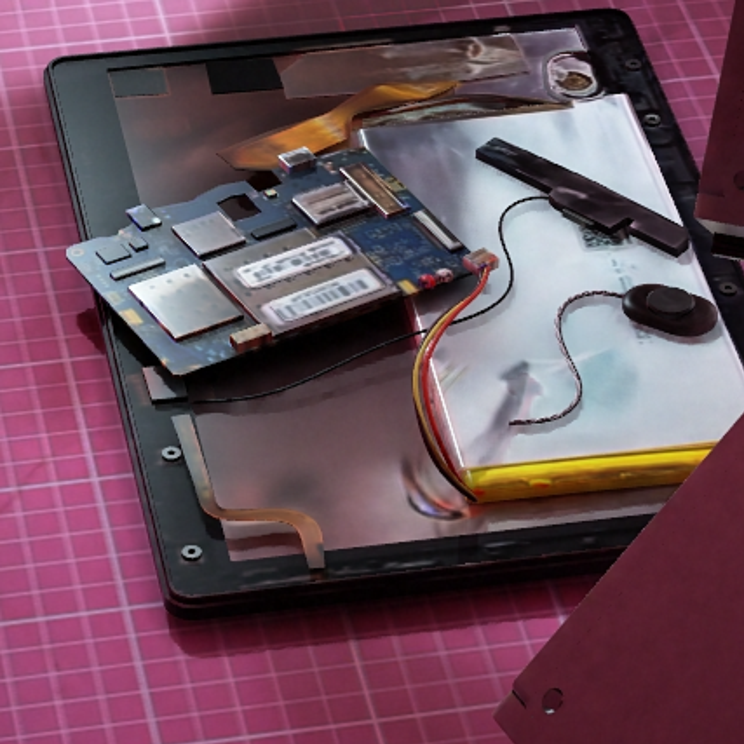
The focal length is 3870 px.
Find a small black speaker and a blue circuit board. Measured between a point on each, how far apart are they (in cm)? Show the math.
Small black speaker: pixel (662, 305), depth ≈ 100.3 cm
Blue circuit board: pixel (380, 232), depth ≈ 102.6 cm
Gap in the image plane ≈ 7.7 cm
Depth gap = 102.6 - 100.3 = 2.3 cm
Total distance = √(gap in the image plane² + depth gap²) = √(7.7² + 2.3²) = 8.0 cm
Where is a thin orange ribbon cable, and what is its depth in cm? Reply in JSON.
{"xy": [194, 460], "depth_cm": 95.0}
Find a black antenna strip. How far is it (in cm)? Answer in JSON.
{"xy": [574, 187], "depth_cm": 104.8}
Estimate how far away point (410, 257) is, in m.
1.02
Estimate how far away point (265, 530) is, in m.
0.94
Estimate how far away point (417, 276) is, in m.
1.01
